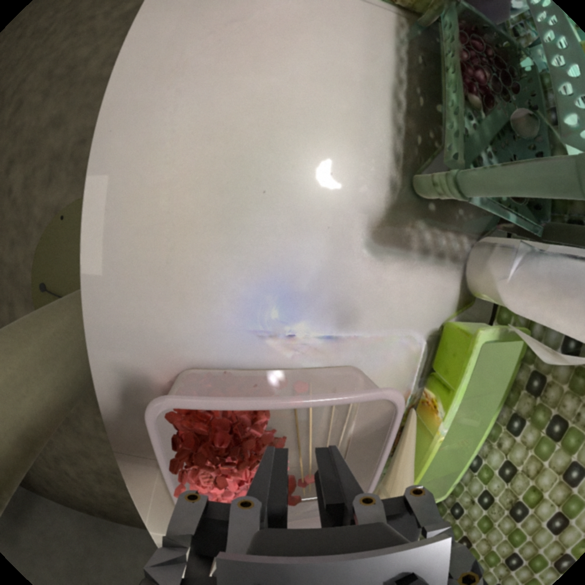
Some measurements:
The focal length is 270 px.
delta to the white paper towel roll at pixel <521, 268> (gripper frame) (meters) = right: 0.221, up: 0.128, forward: 0.055
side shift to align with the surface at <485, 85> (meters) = right: 0.210
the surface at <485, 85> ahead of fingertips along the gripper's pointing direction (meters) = 0.014
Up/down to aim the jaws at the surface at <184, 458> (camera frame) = down
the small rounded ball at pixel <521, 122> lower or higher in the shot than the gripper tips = higher
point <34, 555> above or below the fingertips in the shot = below
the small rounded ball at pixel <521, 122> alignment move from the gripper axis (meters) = right: 0.269, up: 0.305
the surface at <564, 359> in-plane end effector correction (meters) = right: 0.259, up: 0.036
